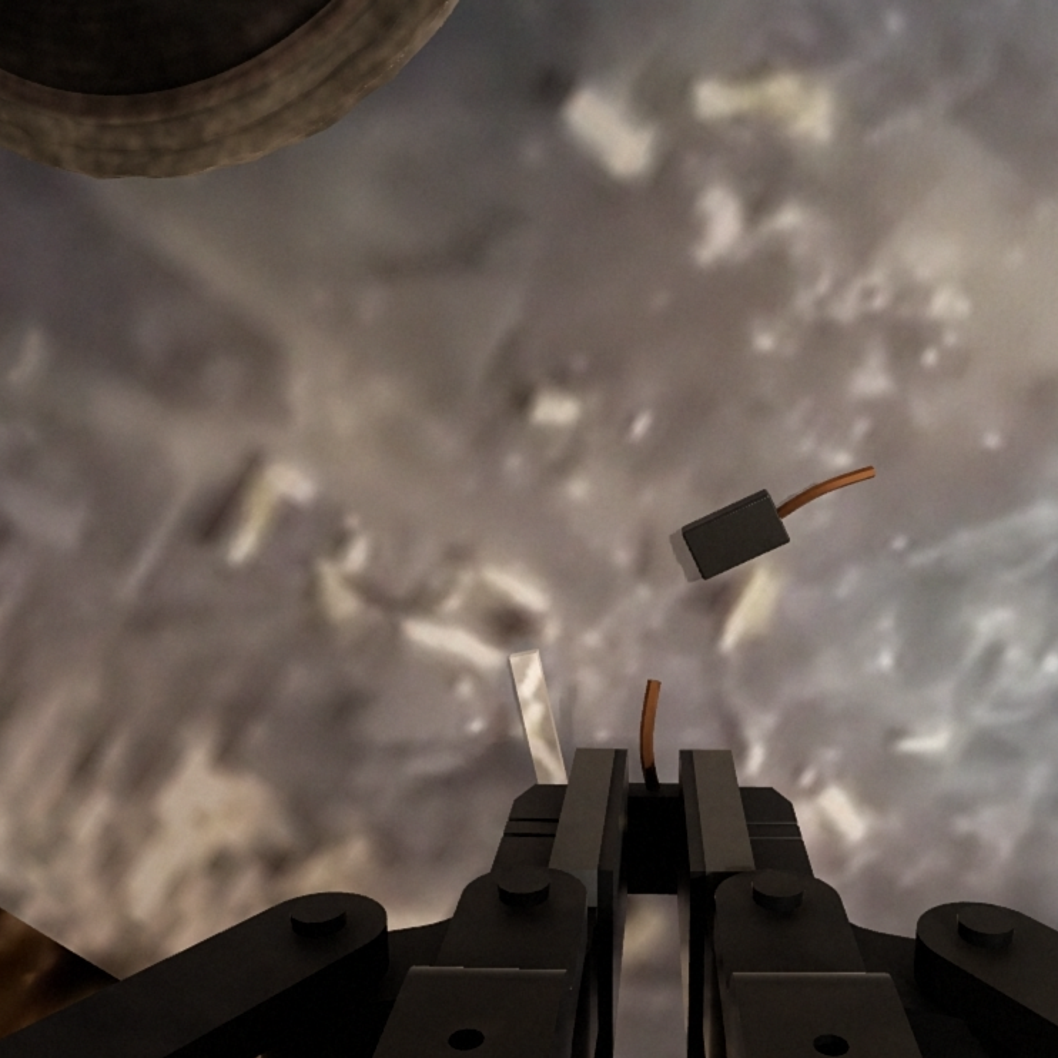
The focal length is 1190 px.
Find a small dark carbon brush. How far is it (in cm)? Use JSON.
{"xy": [762, 522], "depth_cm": 17.3}
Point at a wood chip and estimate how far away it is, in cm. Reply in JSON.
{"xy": [524, 670], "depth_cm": 18.1}
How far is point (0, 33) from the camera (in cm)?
14.3
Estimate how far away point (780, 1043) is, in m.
0.083
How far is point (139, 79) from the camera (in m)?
0.139
